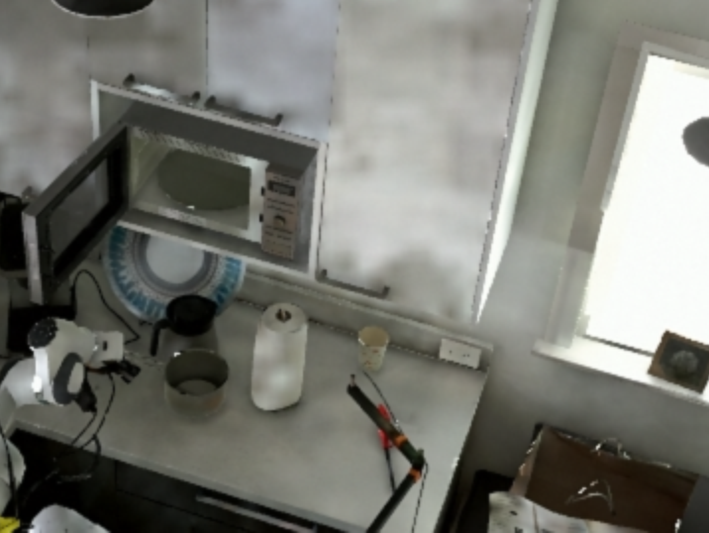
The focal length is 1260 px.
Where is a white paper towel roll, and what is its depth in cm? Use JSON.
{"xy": [286, 365], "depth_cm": 329.5}
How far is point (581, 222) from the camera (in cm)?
324.8
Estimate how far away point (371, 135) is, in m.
2.797
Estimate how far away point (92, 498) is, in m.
3.401
